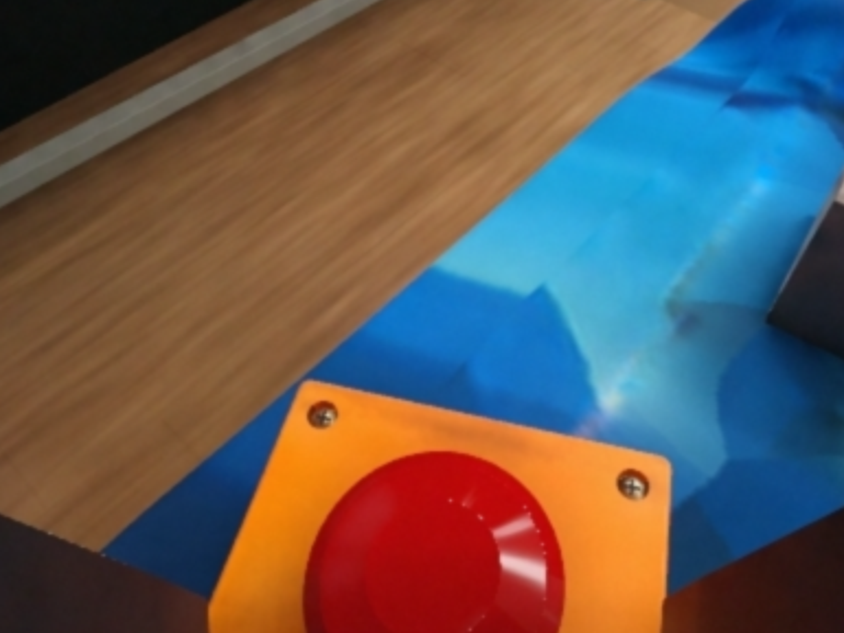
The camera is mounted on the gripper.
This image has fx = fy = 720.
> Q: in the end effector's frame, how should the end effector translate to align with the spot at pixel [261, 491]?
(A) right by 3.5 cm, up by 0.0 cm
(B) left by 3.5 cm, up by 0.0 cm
(B)
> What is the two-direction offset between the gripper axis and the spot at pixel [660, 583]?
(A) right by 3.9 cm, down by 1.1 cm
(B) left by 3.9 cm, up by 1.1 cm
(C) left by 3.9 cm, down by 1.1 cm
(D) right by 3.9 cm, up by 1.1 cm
(A)
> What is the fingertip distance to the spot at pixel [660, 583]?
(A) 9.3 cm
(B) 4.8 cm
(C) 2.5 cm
(B)
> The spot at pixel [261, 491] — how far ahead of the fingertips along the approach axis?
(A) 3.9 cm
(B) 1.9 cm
(A)
